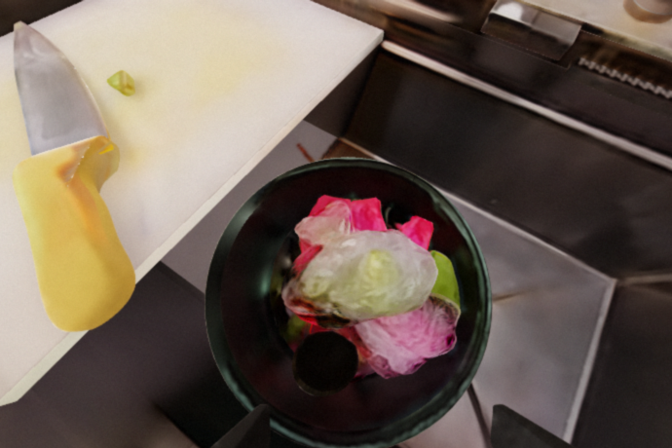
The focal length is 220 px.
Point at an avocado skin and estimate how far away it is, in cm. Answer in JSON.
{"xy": [334, 358], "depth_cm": 23.5}
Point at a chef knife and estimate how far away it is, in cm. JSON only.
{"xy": [98, 286], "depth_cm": 10.3}
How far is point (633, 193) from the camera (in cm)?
21.6
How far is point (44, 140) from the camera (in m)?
0.146
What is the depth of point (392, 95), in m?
0.273
